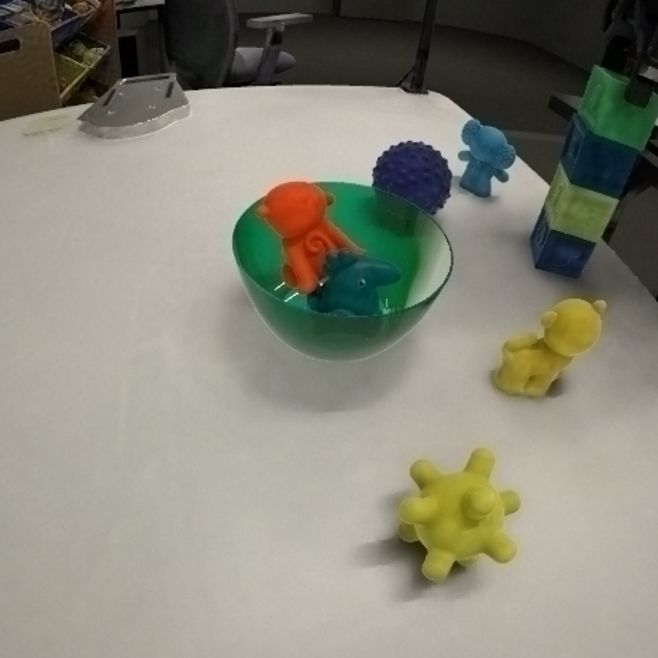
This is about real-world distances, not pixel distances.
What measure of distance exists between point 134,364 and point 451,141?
56.5cm

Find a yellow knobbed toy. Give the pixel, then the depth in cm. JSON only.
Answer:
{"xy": [451, 531], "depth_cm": 19.9}

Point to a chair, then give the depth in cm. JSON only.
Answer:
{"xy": [203, 11], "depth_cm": 118.4}

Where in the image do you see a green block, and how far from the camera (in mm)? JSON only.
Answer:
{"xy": [600, 97], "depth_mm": 293}

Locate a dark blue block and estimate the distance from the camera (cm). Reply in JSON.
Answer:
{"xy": [609, 175], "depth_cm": 32.7}

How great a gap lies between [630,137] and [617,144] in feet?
0.05

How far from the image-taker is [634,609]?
0.20 meters

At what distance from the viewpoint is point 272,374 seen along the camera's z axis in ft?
1.04

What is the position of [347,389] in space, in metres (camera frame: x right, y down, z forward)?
(0.013, 0.043, 0.314)

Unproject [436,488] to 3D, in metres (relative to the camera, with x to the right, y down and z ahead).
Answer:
(0.055, 0.084, 0.218)

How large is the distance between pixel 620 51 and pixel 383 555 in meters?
0.46

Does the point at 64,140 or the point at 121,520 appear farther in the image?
the point at 64,140

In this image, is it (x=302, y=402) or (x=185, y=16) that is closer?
(x=302, y=402)

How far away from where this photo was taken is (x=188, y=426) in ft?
0.93

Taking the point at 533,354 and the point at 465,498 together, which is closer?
the point at 465,498

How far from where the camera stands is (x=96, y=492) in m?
0.24

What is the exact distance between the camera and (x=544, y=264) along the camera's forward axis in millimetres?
422

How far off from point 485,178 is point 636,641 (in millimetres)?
499

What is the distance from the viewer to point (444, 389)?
319mm

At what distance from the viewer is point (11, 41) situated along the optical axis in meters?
0.76

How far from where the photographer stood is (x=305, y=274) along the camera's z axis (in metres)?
0.32
